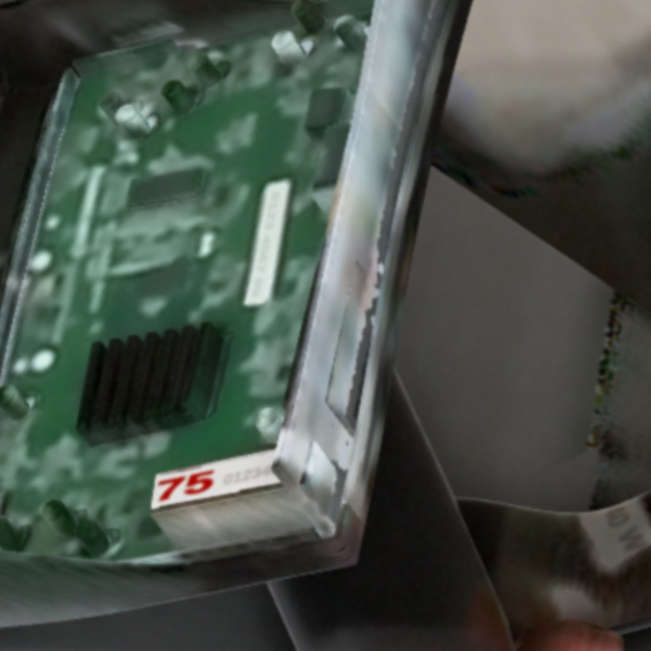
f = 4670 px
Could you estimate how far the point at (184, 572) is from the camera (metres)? Seen from the camera, the point at (184, 572) lies at a depth of 1.013 m.
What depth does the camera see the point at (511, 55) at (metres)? The point at (511, 55) appears at a camera distance of 1.200 m.
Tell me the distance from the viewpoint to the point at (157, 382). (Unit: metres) The point at (157, 382) is at a depth of 1.049 m.
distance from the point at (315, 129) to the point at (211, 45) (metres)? As the crow flies, the point at (315, 129) to the point at (211, 45) is 0.054 m.
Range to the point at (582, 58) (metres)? In camera coordinates, the point at (582, 58) has a depth of 1.182 m.
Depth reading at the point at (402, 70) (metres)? The range from the camera to the point at (402, 70) is 1.069 m.
